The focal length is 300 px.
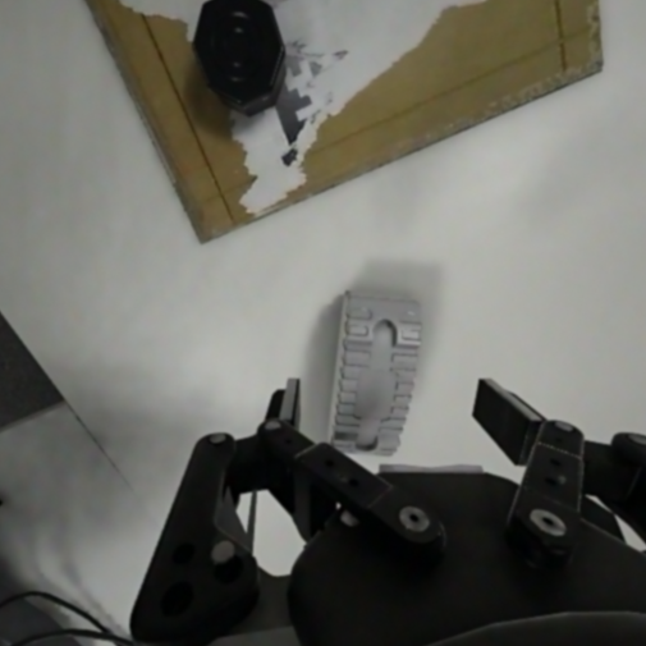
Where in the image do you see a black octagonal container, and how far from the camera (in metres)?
(242, 58), 0.183 metres

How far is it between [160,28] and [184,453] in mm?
335

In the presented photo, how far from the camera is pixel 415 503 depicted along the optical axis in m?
0.070

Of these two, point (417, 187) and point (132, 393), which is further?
point (132, 393)

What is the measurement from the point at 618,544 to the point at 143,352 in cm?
30.0

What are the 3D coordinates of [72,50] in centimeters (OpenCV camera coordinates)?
(-16.8, -17.9, 20.5)

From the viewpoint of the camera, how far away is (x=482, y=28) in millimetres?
207

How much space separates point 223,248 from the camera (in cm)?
24.0

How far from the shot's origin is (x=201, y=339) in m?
0.260

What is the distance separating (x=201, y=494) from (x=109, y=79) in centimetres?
27.4

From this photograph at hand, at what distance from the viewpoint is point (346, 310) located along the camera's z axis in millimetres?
228

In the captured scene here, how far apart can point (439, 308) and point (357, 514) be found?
0.702 ft

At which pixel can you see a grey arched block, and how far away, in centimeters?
[388,334], 21.9 centimeters

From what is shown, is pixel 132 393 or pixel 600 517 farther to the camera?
pixel 132 393

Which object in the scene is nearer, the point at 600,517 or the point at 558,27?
the point at 600,517

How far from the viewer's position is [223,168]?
0.222 m

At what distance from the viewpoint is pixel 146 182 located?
0.227 meters

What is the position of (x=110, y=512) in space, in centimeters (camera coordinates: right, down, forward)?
(-23.6, 21.2, 30.9)

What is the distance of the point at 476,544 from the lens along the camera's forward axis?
0.220 ft
